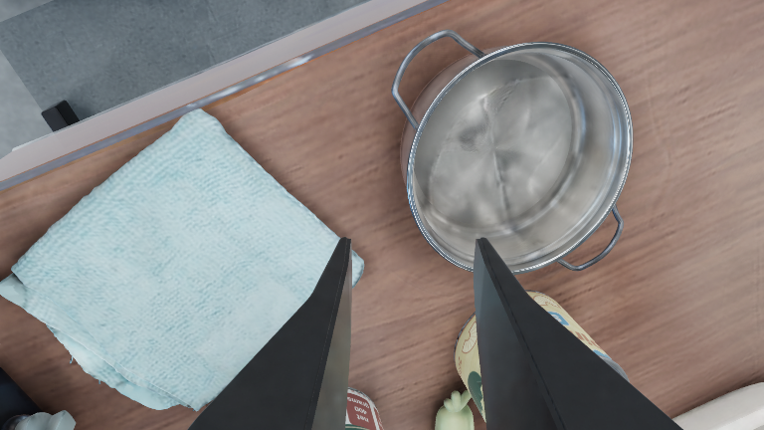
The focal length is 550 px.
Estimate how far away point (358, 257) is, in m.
0.250
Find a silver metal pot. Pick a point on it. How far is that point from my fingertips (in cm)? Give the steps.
Where the fingertips would meet: at (413, 256), depth ≈ 14.8 cm
Silver metal pot: at (561, 112), depth ≈ 25.0 cm
Ahead = object depth - fingertip depth = 25.0 - 14.8 = 10.2 cm
Right of the fingertips ≈ 7.4 cm
Down from the fingertips ≈ -5.8 cm
Straight-line distance = √(ahead² + right² + down²) = √(10.2² + 7.4² + (-5.8)²) = 13.9 cm
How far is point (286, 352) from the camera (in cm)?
10.3
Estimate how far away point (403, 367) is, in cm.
28.9
